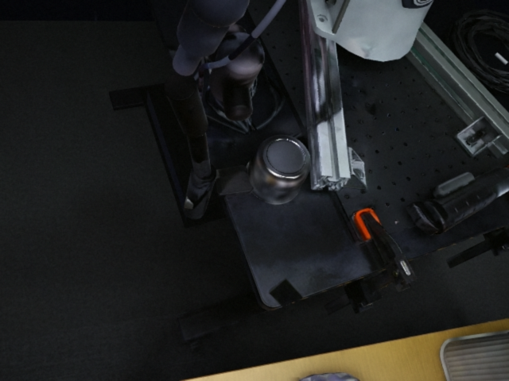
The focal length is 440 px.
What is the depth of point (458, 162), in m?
0.64
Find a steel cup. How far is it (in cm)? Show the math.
Pixel: (273, 181)
Opposite edges: (261, 200), (294, 137)
Size in the image = √((294 - 261)² + (200 - 137)²) = 71 px
Physical size ≈ 8.9 cm
Depth = focal length · physical size / size in the image = 440 · 8.9 / 71 = 55.2 cm
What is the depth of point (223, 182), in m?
0.54
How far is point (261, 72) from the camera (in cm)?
62.9
